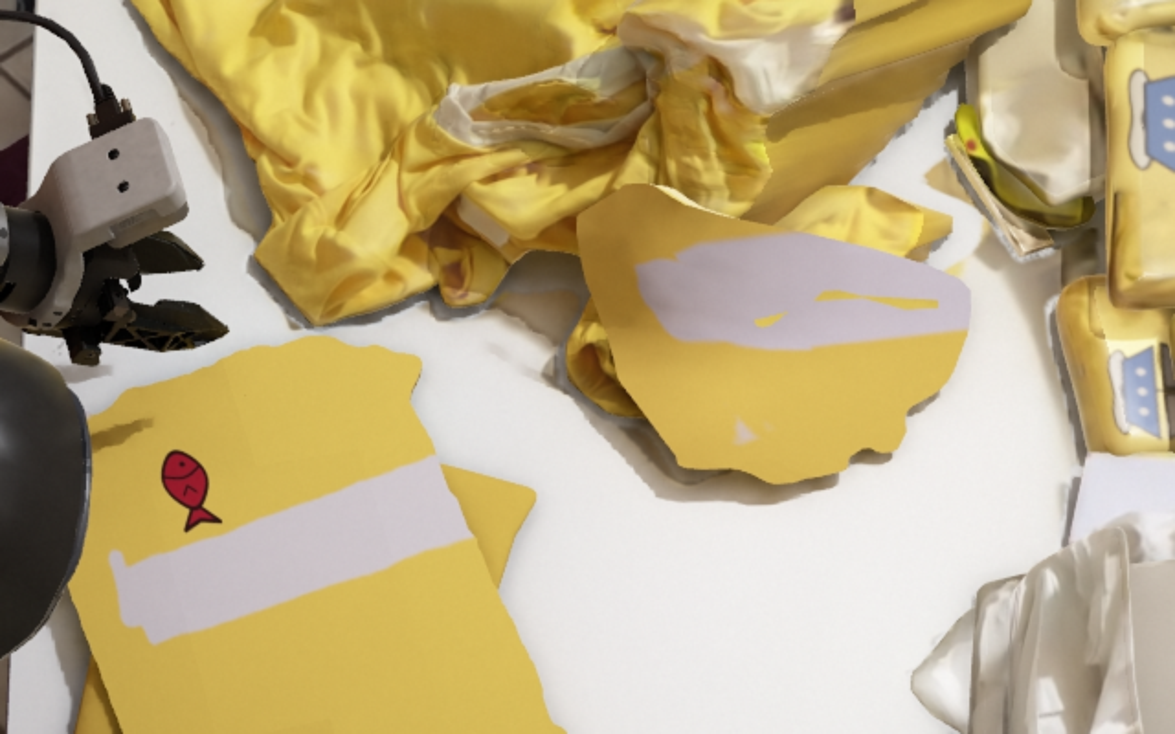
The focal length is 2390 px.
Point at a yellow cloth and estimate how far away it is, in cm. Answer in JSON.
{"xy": [799, 331], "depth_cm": 133.6}
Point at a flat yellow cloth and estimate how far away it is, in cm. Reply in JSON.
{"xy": [485, 500], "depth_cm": 126.0}
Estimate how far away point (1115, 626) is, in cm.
122.0
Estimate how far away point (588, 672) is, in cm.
123.5
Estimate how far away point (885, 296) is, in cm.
136.7
